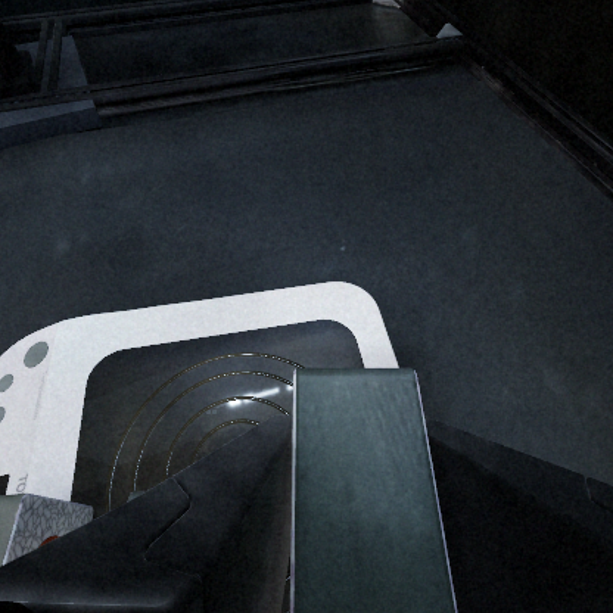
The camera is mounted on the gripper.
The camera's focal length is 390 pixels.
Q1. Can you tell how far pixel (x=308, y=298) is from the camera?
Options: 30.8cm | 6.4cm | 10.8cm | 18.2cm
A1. 18.2cm

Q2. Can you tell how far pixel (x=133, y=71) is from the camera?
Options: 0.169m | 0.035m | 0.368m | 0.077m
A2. 0.368m

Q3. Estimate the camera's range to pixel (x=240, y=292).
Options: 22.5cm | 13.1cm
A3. 22.5cm

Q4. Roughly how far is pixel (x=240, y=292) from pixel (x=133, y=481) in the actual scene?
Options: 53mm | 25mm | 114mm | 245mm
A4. 114mm

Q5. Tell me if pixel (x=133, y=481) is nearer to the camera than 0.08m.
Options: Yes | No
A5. No

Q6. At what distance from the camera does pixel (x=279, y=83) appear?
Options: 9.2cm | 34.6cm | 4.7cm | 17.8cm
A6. 34.6cm

